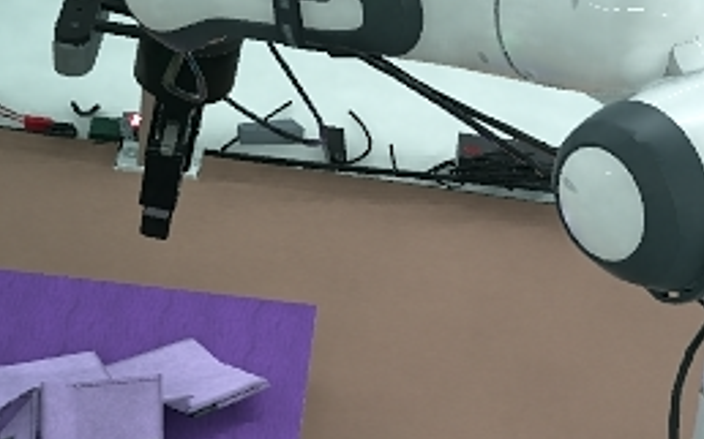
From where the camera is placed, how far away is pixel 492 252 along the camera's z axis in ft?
8.83

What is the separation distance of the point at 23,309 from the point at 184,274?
24.0cm

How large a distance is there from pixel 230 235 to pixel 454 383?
0.972 feet

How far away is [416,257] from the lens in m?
2.67

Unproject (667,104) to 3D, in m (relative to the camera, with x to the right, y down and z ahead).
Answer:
(0.182, -0.066, 1.579)

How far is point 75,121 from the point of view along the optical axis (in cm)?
283.2

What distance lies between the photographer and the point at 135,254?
103.73 inches

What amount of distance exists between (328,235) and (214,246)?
115 millimetres

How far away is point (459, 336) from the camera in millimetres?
2575

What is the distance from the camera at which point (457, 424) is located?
8.099 ft

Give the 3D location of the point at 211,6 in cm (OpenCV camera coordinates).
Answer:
(-9.1, -13.8, 178.5)

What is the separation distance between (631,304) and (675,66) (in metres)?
1.04

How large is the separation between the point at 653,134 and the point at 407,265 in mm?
1117

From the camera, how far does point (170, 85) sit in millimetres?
1939

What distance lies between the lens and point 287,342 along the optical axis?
2411mm

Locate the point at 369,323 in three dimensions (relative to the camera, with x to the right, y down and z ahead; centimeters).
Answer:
(1.7, 9.7, 258.0)

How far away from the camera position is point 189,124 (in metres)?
2.03
